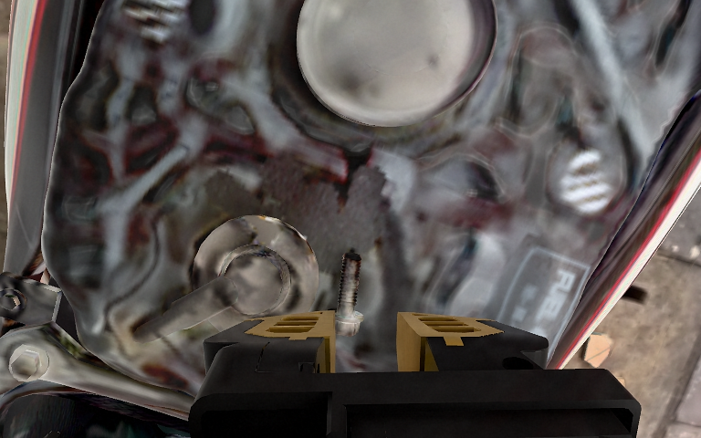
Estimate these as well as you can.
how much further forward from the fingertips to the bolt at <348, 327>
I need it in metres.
0.007 metres.
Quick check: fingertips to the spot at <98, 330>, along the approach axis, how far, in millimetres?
18 millimetres.
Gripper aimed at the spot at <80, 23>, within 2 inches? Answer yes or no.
No.
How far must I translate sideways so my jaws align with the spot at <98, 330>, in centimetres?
Left by 10.4 centimetres.
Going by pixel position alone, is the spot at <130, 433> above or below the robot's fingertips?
Below.
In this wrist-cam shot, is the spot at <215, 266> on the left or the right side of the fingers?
Left.
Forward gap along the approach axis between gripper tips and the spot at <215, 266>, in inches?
0.6 inches.
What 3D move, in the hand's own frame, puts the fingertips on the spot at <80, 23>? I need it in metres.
Left by 0.094 metres / up by 0.103 metres / forward by 0.018 metres.
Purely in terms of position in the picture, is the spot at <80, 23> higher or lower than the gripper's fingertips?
Higher.
